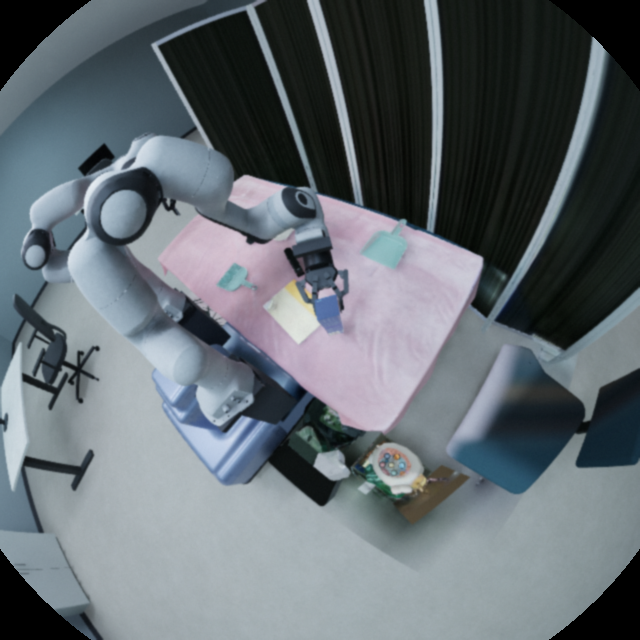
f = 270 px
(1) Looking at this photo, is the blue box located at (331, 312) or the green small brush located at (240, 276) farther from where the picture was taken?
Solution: the green small brush
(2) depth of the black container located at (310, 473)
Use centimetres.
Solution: 110.0 cm
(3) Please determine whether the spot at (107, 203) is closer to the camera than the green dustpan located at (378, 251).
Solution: yes
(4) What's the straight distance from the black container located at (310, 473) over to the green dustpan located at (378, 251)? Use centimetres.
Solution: 99.4 cm
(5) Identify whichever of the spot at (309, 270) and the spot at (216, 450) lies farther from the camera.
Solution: the spot at (216, 450)
